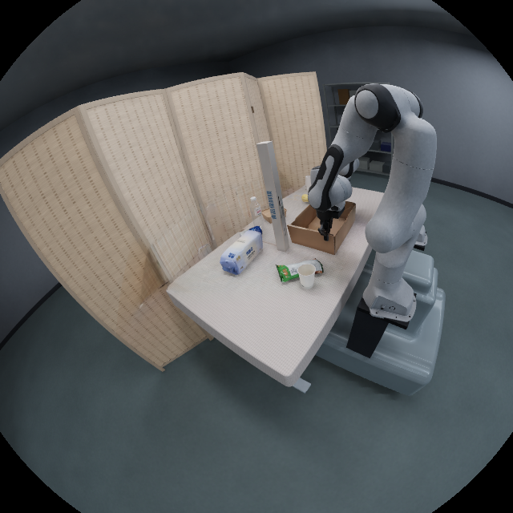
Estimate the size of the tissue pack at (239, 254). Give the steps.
Physical size ≈ 25.7 cm
Edges: (225, 270), (259, 232)
Size in the image = √((259 - 225)² + (270 - 232)²) = 51 px
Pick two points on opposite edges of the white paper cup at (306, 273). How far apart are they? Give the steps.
Physical size ≈ 10.4 cm
Edges: (306, 263), (306, 289)
Size in the image = 289 - 263 = 26 px
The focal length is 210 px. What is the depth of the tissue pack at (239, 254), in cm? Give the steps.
Distance from the camera = focal length × physical size / size in the image = 210 × 25.7 / 51 = 105.8 cm
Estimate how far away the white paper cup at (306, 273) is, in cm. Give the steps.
Distance from the camera = focal length × physical size / size in the image = 210 × 10.4 / 26 = 84.0 cm
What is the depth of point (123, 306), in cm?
101.1
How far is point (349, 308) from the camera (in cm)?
112.8
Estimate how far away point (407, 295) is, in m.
0.604
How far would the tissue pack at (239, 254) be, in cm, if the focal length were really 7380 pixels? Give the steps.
Distance from the camera = focal length × physical size / size in the image = 7380 × 25.7 / 51 = 3718.9 cm
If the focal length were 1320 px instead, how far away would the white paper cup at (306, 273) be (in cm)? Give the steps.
Distance from the camera = focal length × physical size / size in the image = 1320 × 10.4 / 26 = 528.0 cm
